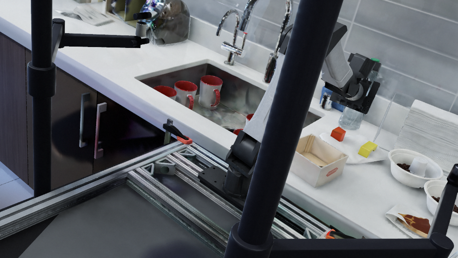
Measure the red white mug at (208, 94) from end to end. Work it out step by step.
Actual span ≈ 13.5 cm
Endpoints: (207, 107), (212, 75)
Span in the image = sqrt((212 - 207)^2 + (107 - 75)^2) = 32 px
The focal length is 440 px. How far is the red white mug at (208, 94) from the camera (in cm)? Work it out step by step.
Distance from the camera = focal length * actual span / span in the image = 440 * 13.5 / 32 = 185.6 cm
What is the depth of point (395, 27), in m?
1.451
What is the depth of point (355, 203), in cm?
112.2
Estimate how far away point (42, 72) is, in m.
0.813
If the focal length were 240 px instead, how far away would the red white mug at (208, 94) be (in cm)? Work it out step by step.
Distance from the camera = focal length * actual span / span in the image = 240 * 13.5 / 32 = 101.2 cm
